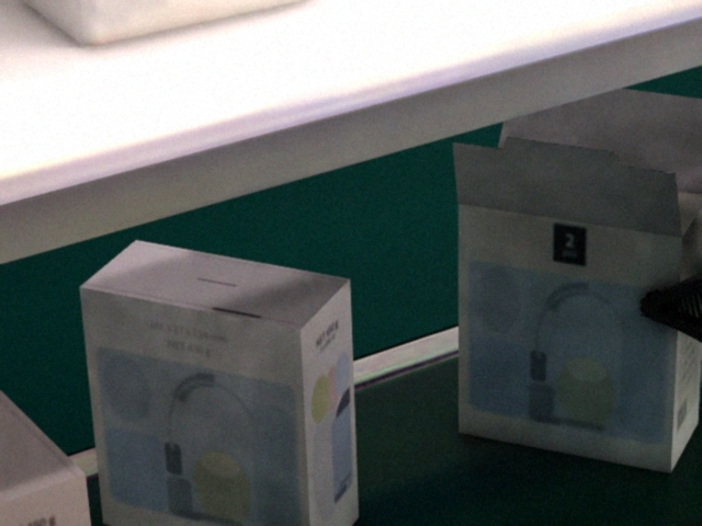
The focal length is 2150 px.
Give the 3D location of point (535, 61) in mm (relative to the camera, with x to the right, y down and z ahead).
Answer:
(120, -131, 1399)

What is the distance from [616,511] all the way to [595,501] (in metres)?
0.022

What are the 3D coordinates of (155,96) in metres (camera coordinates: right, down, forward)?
(-0.120, -0.102, 1.313)

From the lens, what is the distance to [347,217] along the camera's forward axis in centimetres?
222.4

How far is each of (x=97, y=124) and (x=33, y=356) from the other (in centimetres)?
72.8

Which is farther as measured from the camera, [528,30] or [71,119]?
[528,30]

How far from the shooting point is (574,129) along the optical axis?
70.78 inches

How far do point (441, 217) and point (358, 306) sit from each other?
21.2 centimetres

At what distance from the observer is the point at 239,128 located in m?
1.297

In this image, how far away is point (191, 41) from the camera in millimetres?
1399

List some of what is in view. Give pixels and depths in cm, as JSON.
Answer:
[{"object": "white carton", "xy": [258, 421], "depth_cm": 161.3}]

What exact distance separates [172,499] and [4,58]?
447 millimetres

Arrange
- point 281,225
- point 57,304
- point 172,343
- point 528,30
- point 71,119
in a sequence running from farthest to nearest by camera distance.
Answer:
1. point 281,225
2. point 57,304
3. point 172,343
4. point 528,30
5. point 71,119

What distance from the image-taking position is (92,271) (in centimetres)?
212.8

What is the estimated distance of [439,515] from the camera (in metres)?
1.725

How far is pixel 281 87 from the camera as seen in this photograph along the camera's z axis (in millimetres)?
1331

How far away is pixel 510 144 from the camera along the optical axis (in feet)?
5.506

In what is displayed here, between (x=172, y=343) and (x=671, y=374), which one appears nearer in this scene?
(x=172, y=343)
